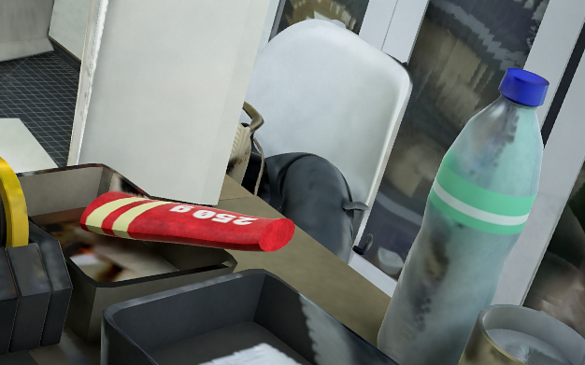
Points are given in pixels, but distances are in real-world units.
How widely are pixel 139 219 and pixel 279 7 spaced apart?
1.911 meters

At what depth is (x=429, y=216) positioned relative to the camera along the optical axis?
68.7 cm

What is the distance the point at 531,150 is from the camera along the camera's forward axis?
0.653 metres

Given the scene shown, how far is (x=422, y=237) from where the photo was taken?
0.697 meters

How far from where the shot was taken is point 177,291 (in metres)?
0.647

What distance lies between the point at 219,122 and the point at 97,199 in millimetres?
139

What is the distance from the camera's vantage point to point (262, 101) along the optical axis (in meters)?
1.600

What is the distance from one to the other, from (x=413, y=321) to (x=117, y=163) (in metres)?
0.294

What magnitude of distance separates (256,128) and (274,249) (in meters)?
0.690

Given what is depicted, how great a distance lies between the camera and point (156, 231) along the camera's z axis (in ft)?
2.336

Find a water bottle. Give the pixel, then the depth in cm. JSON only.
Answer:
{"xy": [426, 310], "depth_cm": 69.5}

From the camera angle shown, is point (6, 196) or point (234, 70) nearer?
point (6, 196)

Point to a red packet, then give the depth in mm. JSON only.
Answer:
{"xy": [182, 229], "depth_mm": 705}

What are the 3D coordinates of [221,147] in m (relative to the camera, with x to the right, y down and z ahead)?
(-0.060, -0.030, 0.850)

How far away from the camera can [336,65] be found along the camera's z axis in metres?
1.537

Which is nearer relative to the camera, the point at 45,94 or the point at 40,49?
the point at 45,94

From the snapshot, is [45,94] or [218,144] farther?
[45,94]

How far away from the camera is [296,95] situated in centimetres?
157.6

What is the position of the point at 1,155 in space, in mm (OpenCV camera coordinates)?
(-246, -23, 851)
